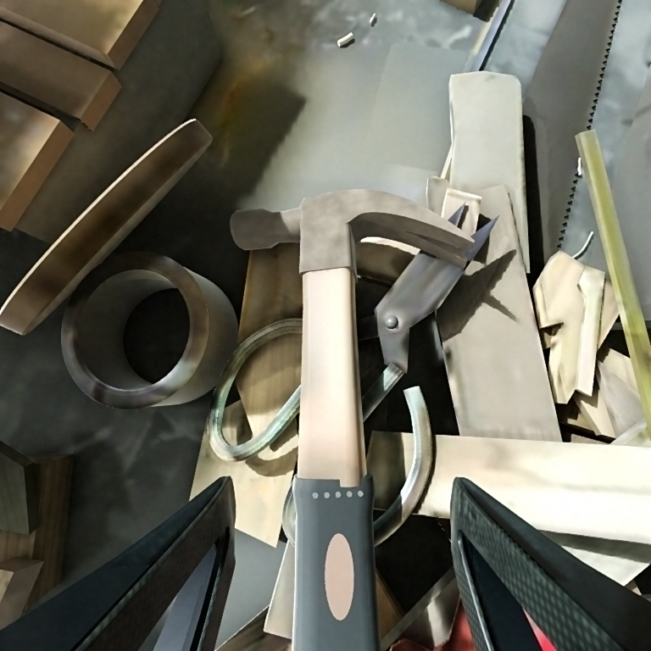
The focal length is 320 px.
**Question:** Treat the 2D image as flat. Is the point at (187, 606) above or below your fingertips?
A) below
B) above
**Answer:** A

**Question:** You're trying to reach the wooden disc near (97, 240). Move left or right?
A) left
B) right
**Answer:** A

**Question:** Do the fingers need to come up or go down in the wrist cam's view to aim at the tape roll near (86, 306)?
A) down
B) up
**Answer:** B

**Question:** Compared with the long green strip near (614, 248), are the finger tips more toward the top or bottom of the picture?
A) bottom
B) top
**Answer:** A

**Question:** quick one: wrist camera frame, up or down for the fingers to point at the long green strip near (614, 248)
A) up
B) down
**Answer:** A

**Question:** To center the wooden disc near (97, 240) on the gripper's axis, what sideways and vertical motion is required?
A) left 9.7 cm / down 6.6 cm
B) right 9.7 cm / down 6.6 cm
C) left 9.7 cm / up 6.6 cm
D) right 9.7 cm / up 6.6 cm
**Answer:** C

